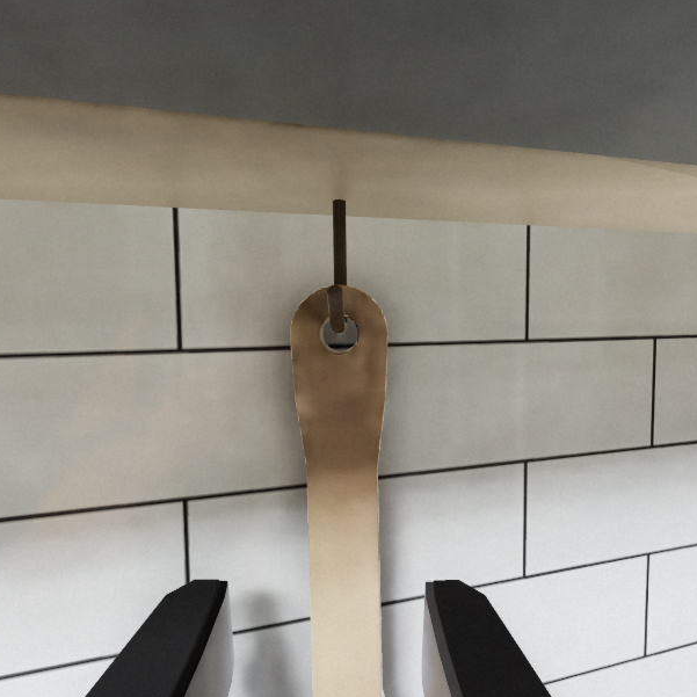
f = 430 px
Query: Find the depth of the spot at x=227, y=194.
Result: 9.4cm
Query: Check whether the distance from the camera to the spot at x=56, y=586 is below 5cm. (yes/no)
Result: No
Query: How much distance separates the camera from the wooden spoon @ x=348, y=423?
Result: 9.2cm
